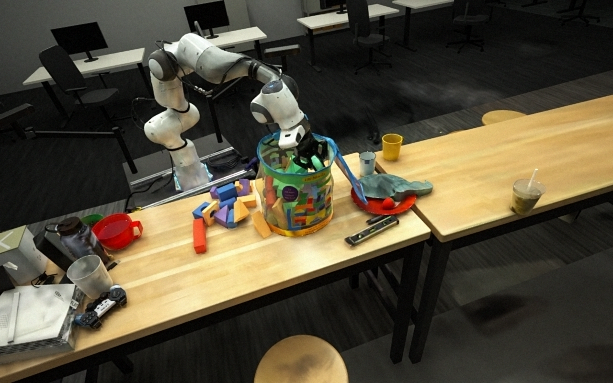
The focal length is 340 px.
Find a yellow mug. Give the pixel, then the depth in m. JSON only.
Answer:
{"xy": [390, 140], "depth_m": 1.599}

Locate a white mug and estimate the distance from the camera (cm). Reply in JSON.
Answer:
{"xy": [368, 165], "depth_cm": 145.2}

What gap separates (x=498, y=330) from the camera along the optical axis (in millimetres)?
1926

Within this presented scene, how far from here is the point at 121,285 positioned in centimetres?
113.9

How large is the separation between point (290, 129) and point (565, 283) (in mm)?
2126

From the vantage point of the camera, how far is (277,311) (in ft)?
7.127

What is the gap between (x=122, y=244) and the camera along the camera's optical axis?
1257 millimetres

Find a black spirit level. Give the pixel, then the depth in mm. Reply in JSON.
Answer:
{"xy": [354, 240], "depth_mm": 1186}

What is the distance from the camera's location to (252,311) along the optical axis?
2192 mm

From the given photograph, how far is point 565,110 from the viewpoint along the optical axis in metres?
1.824

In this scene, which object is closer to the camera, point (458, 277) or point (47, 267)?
point (47, 267)

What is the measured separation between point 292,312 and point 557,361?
57.60 inches

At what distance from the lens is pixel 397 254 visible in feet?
4.085

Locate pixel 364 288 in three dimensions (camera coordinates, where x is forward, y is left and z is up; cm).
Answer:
(224.0, -38.4, -64.6)

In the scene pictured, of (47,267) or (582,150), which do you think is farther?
(582,150)

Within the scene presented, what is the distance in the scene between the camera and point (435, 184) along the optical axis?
4.666ft

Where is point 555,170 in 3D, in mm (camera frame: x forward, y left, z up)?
(1428, -1056, 90)

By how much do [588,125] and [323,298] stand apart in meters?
1.748

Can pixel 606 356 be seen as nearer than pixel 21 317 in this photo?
No

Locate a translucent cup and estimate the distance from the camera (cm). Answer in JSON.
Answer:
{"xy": [89, 275], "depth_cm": 103.0}

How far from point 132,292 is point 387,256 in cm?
88.6

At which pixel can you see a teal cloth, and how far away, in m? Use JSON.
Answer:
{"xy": [401, 190], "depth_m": 1.324}
